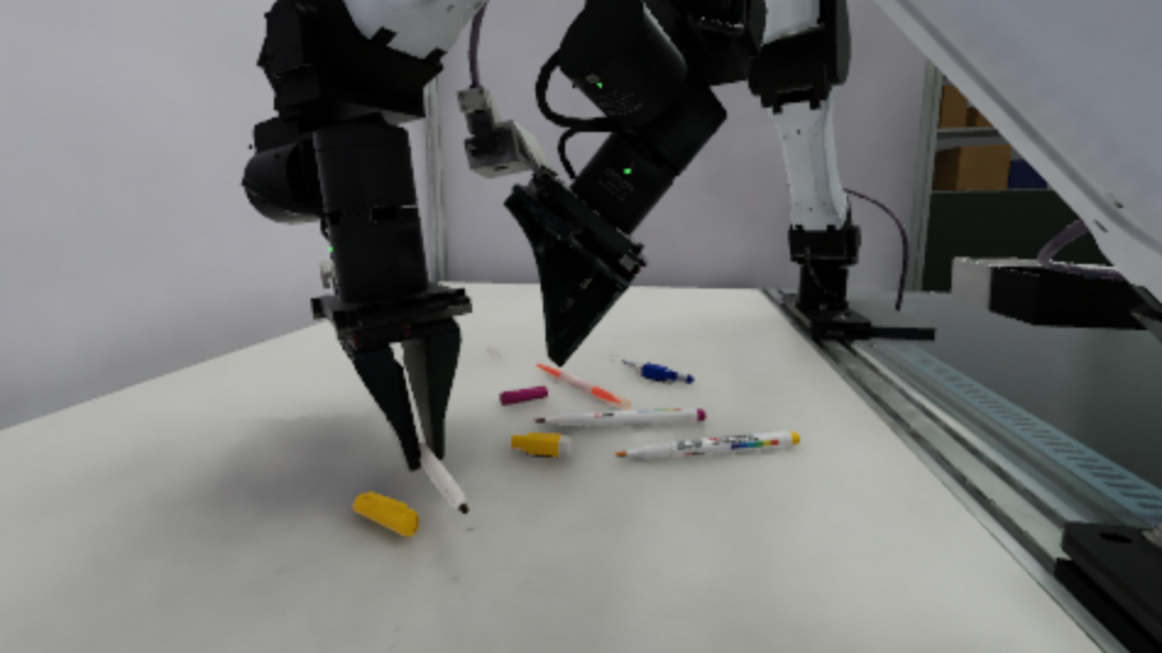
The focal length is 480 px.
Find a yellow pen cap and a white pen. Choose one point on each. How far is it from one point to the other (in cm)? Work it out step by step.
Yellow pen cap: at (365, 502), depth ≈ 27.2 cm
White pen: at (600, 419), depth ≈ 38.0 cm
Gap across the image ≈ 14.3 cm
Depth gap = 38.0 - 27.2 = 10.8 cm
Distance = sqrt(gap across the image^2 + depth gap^2) = sqrt(14.3^2 + 10.8^2) = 17.9 cm
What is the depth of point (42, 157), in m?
0.446
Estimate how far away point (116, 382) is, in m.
0.510
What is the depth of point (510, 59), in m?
1.091
